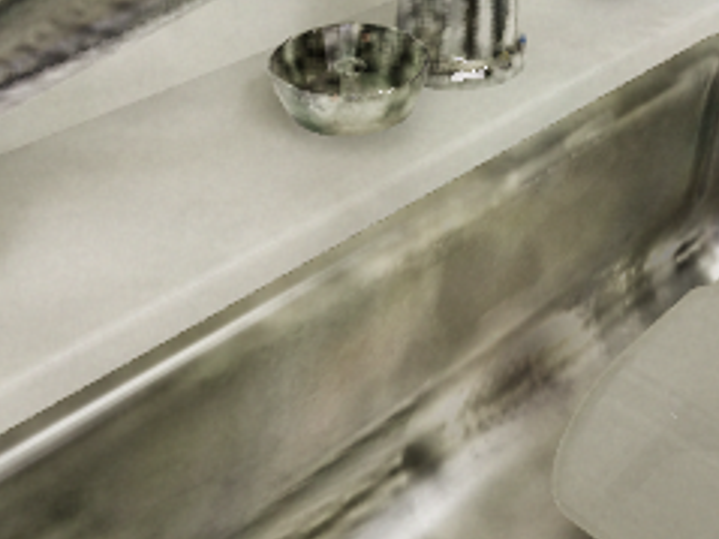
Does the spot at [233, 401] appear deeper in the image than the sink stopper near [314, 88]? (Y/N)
N
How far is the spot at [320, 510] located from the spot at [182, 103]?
15.2 centimetres
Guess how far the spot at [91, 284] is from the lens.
22.5 centimetres
